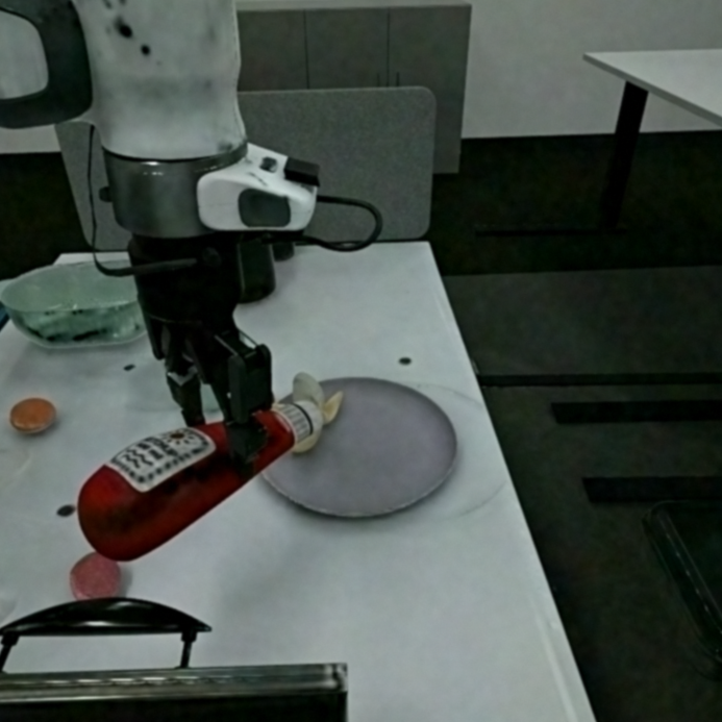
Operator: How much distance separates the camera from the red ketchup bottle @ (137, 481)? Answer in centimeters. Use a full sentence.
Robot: The distance between the lens and the red ketchup bottle @ (137, 481) is 46.3cm.
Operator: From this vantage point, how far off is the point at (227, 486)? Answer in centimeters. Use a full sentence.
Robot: The point at (227, 486) appears at a camera distance of 51.0cm.
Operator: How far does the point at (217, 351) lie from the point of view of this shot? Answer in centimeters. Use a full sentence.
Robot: The distance from the camera to the point at (217, 351) comes out to 44.1cm.
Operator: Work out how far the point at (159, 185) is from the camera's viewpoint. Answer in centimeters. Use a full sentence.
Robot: The point at (159, 185) has a depth from the camera of 36.3cm.
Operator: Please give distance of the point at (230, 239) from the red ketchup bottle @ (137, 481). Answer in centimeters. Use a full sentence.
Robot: In the real scene, the point at (230, 239) and the red ketchup bottle @ (137, 481) are separated by 19.7cm, point to point.
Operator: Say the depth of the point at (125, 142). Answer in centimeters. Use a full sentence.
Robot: The estimated depth of the point at (125, 142) from the camera is 35.4cm.
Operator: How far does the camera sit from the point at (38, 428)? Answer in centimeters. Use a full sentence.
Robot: The point at (38, 428) lies at roughly 86.3cm from the camera.
